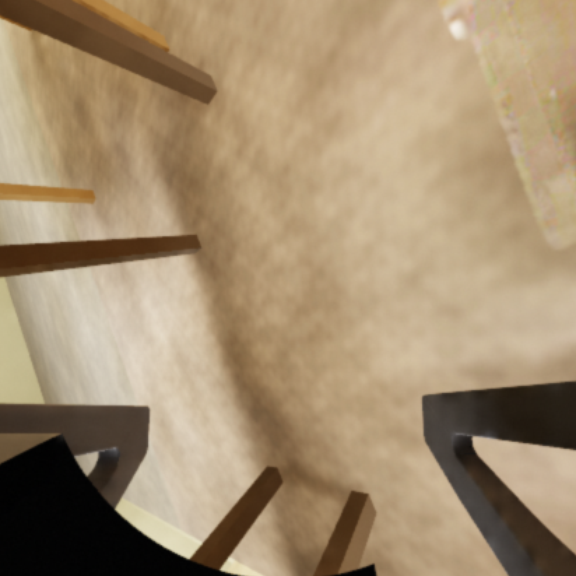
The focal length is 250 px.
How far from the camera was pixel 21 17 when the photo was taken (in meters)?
0.47

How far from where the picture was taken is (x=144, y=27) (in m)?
0.83

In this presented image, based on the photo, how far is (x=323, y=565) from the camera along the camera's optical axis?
2.234 ft

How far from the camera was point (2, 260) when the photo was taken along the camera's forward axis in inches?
23.63

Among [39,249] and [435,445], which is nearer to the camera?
[435,445]

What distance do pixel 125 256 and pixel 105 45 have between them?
542 millimetres

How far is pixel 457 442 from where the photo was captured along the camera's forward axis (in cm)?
7.2

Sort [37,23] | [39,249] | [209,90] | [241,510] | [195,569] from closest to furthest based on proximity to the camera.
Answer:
1. [195,569]
2. [37,23]
3. [39,249]
4. [209,90]
5. [241,510]

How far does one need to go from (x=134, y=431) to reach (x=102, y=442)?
14 millimetres

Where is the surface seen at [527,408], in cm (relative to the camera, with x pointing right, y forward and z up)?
(4.5, 5.0, -2.2)

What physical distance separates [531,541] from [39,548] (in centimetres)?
8.1

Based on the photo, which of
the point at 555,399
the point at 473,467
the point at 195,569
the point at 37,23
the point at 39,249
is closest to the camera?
the point at 195,569

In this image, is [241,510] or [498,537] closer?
[498,537]

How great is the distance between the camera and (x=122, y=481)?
0.236 feet

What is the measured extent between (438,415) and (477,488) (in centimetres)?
1.7

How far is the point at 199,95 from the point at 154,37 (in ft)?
1.09

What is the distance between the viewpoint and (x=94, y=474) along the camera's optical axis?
68 millimetres

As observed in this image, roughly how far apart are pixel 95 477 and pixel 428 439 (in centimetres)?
9.4

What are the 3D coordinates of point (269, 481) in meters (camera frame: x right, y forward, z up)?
(-0.074, 1.015, -0.714)

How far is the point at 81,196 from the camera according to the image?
4.879 ft

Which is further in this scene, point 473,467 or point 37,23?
point 37,23

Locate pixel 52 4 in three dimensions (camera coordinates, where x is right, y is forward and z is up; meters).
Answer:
(-0.483, 0.478, 0.587)

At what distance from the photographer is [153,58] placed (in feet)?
2.09
